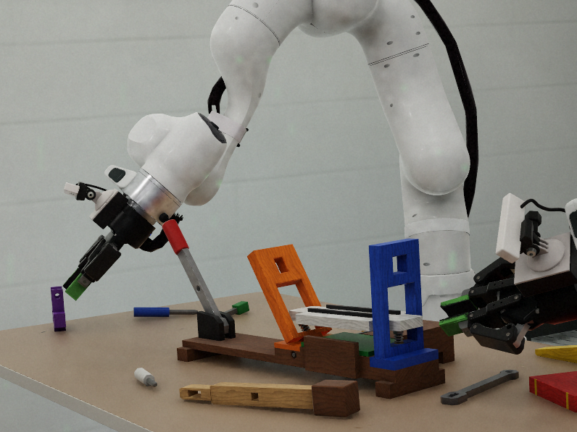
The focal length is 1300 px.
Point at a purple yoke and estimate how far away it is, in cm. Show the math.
Location: (57, 311)
Opposite edges: (56, 286), (60, 331)
Size in pixels = √((60 - 56)² + (331 - 286)²) = 45 px
Physical size ≈ 7.4 cm
Distance from the camera = focal length × physical size / size in pixels = 1300 × 7.4 / 45 = 213.8 cm
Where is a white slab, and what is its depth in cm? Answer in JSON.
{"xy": [332, 313], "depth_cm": 155.8}
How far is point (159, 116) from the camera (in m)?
2.112
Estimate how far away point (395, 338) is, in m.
1.501
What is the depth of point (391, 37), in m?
2.182
